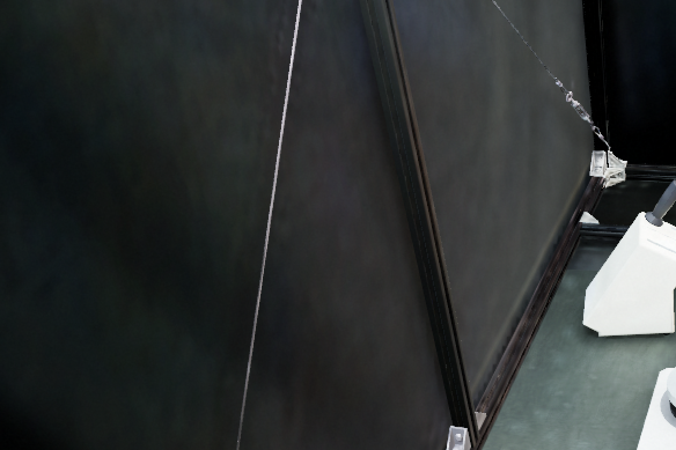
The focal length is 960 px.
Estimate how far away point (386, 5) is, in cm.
74.9
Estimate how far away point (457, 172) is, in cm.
98.1
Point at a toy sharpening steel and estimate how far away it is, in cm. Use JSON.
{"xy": [655, 218], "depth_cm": 111.5}
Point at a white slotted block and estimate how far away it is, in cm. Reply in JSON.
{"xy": [638, 270], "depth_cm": 110.0}
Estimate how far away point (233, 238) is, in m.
0.638
